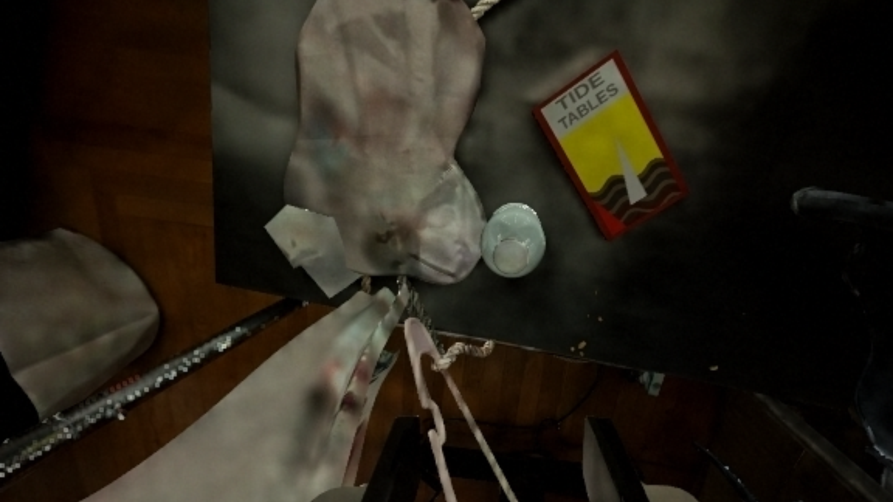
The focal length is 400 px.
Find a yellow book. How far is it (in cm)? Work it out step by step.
Location: (585, 118)
Edges: (573, 80), (651, 215)
Span in the image = √((651 - 573)² + (215 - 80)²) = 156 px
Actual span ≈ 17.7 cm
Distance = focal length · actual span / span in the image = 400 · 17.7 / 156 = 45.4 cm
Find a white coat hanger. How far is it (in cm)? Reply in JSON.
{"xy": [417, 343], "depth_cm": 38.8}
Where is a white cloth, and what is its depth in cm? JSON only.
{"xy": [403, 96], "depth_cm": 44.0}
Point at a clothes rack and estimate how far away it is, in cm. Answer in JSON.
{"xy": [22, 456], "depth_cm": 25.6}
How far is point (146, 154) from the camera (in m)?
0.957
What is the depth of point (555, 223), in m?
0.513
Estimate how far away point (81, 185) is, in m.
0.988
